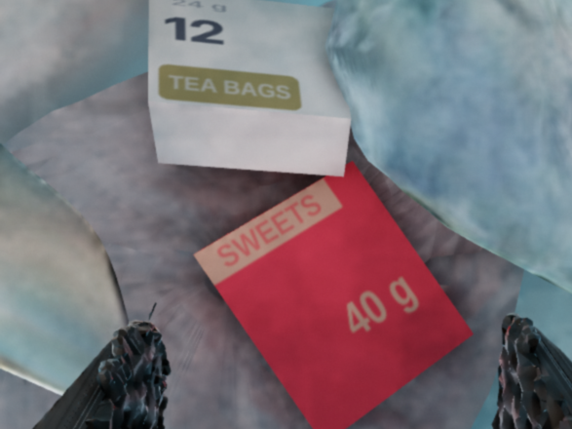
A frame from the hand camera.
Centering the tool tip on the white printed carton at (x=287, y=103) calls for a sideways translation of 1 centimeter to the left.
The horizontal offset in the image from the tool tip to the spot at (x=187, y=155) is 4 centimeters to the left.
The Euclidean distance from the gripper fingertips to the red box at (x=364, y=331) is 10 centimeters.
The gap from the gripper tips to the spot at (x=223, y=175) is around 13 centimeters.
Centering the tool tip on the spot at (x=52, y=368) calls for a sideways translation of 6 centimeters to the left.
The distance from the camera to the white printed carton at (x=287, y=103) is 19 centimeters.
